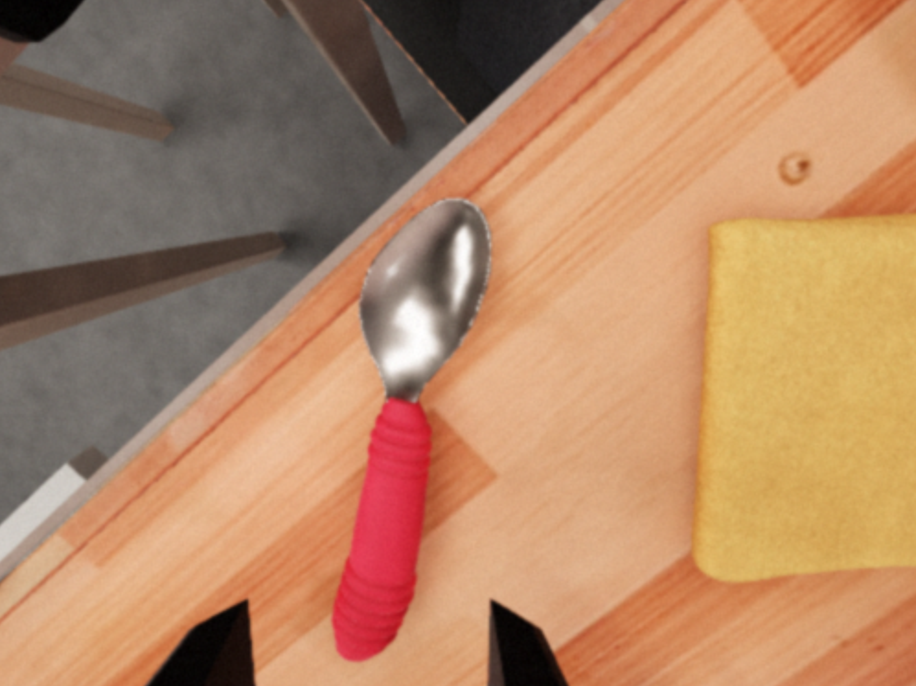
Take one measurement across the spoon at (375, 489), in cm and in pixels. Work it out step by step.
Actual size ≈ 13.8 cm
Edge pixels: (337, 652), (446, 198)
Size in the image = √((446 − 337)² + (652 − 198)²) = 467 px
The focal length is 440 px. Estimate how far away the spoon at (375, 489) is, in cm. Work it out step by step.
Distance = focal length × actual size ÷ size in the image = 440 × 13.8 ÷ 467 = 13.0 cm
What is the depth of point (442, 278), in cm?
12.7
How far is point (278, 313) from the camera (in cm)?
10.6
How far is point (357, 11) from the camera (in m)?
0.304
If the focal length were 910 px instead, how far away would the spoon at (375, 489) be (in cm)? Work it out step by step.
Distance = focal length × actual size ÷ size in the image = 910 × 13.8 ÷ 467 = 26.9 cm
